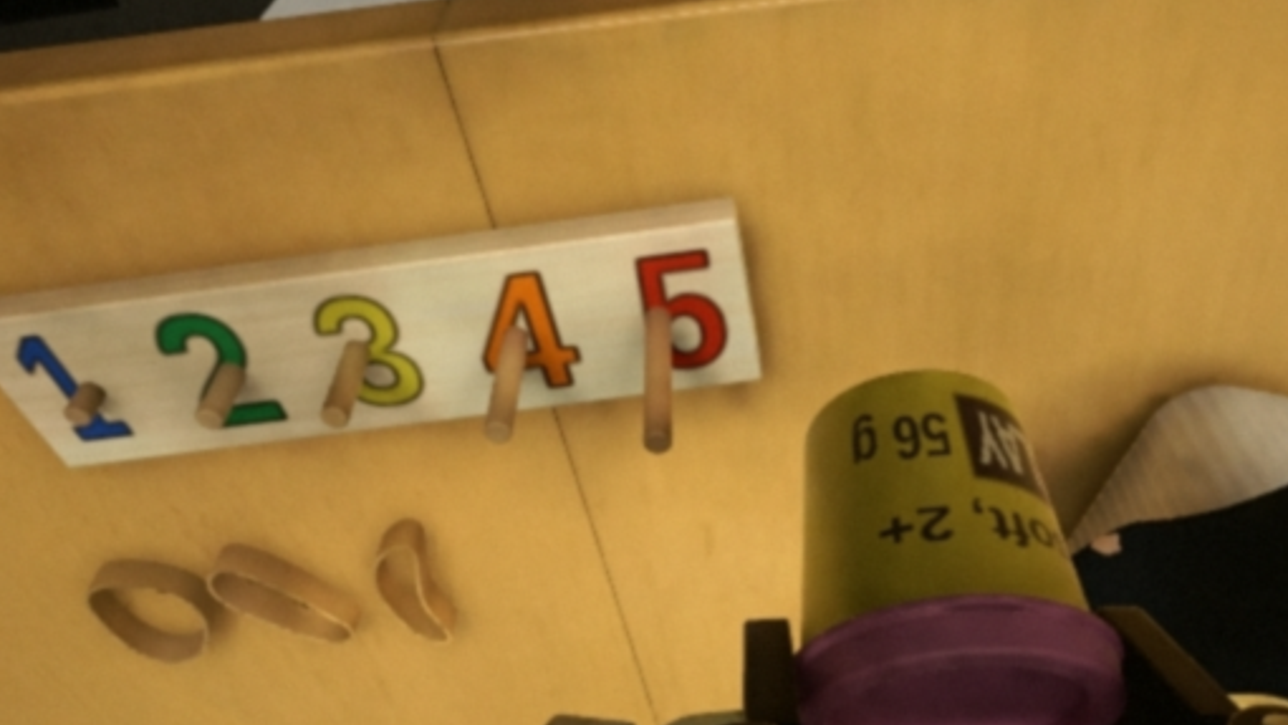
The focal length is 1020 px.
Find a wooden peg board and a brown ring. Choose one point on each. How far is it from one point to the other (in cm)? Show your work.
Wooden peg board: pixel (46, 347), depth ≈ 28.1 cm
Brown ring: pixel (183, 584), depth ≈ 36.2 cm
Gap across the image ≈ 7.2 cm
Depth gap = 36.2 - 28.1 = 8.1 cm
Total distance = √(gap across the image² + depth gap²) = √(7.2² + 8.1²) = 10.8 cm
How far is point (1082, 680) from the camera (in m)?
0.14
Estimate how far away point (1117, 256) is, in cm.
29.5
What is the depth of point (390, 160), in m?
0.26
